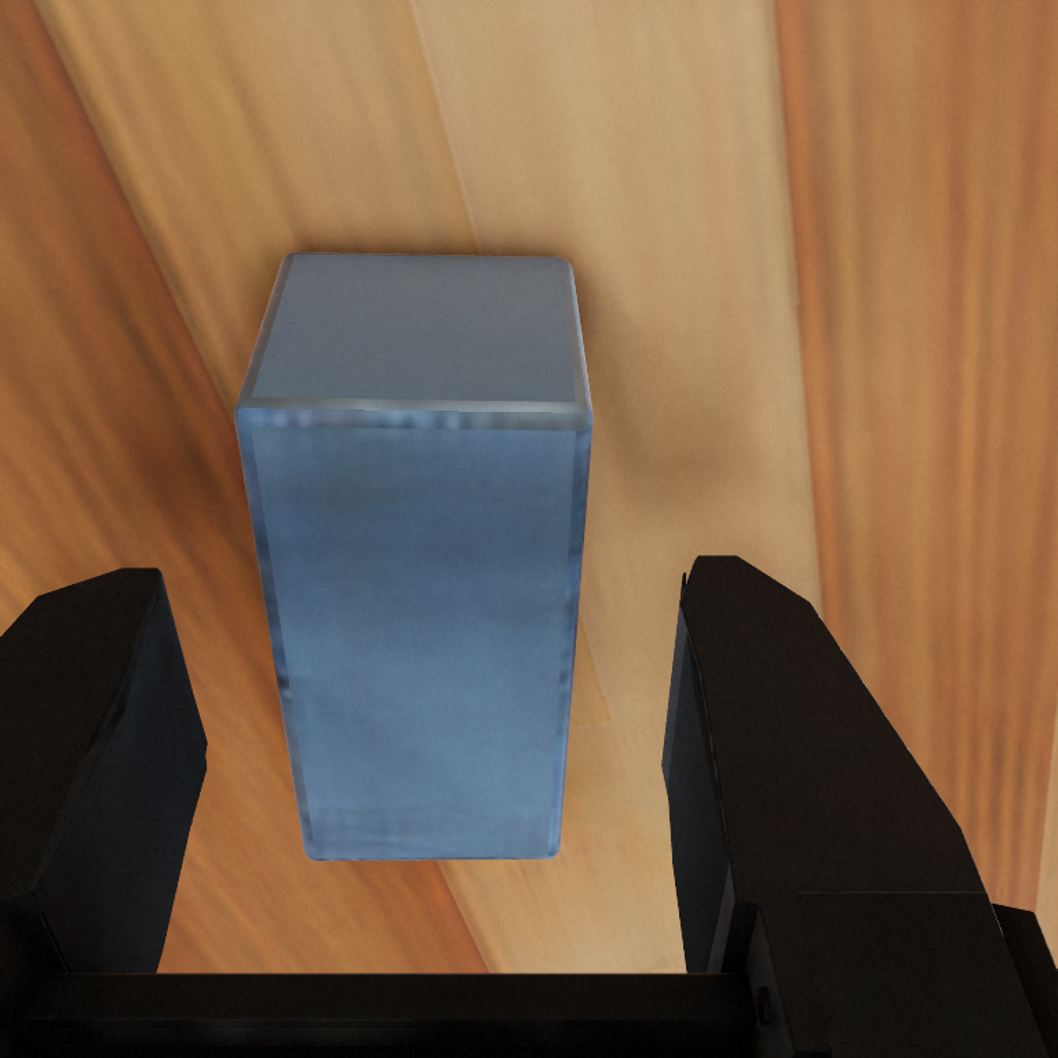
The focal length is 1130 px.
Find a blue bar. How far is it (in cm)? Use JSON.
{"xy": [445, 445], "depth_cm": 9.1}
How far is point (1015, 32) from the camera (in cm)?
10.0
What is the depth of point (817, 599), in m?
0.142
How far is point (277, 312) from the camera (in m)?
0.100
